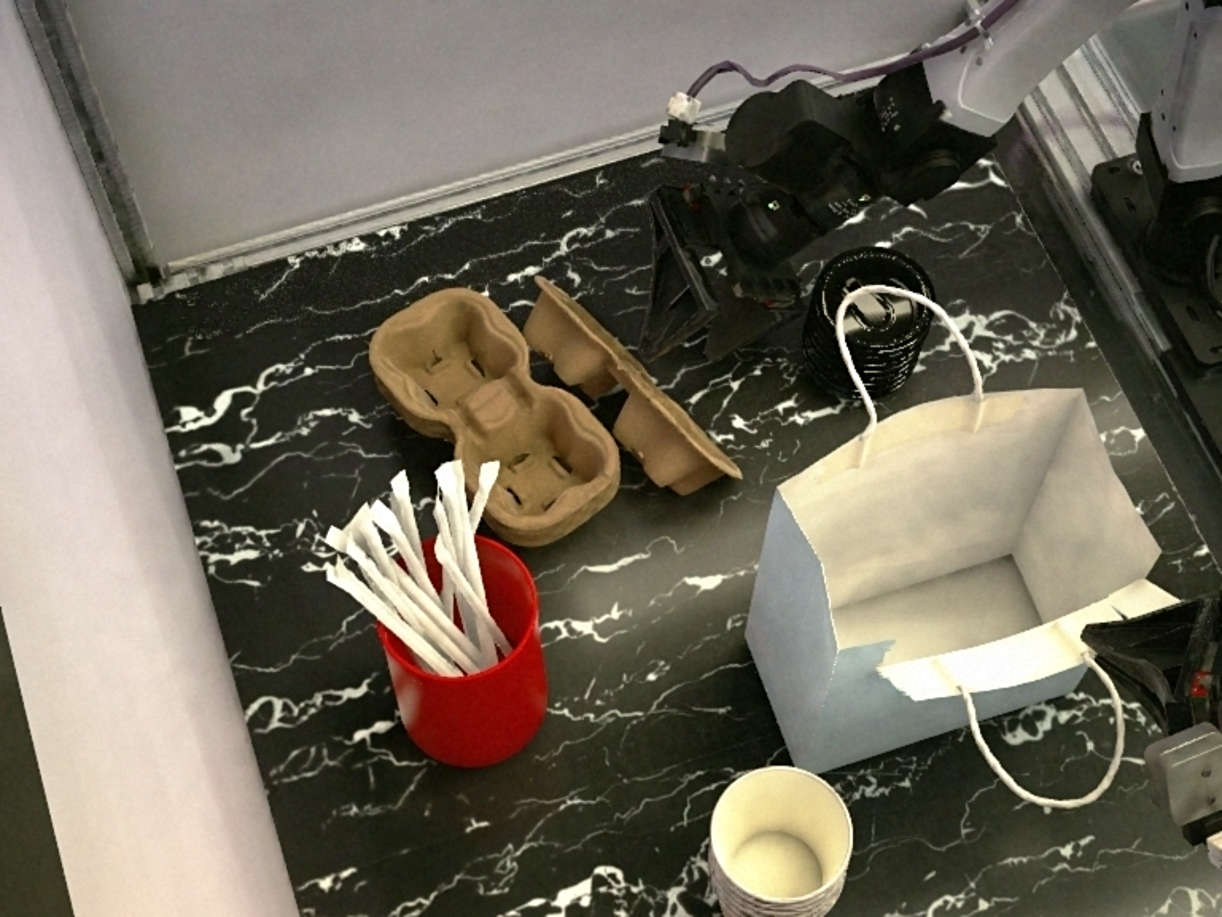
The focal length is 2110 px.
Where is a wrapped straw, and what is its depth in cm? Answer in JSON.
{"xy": [379, 508], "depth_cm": 134.6}
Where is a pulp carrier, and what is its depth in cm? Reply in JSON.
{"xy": [505, 401], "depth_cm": 155.3}
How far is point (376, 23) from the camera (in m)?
1.598
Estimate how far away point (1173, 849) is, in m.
1.447
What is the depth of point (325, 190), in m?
1.744
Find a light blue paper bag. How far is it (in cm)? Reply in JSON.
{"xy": [949, 499], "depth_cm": 143.3}
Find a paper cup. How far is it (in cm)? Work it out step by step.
Position in the image: (761, 849)
Edges: (731, 784), (832, 885)
Size in the image = sqrt((832 - 731)^2 + (885 - 784)^2) = 143 px
True size: about 8.7 cm
Depth = focal length * true size / size in the image = 2110 * 8.7 / 143 = 128.4 cm
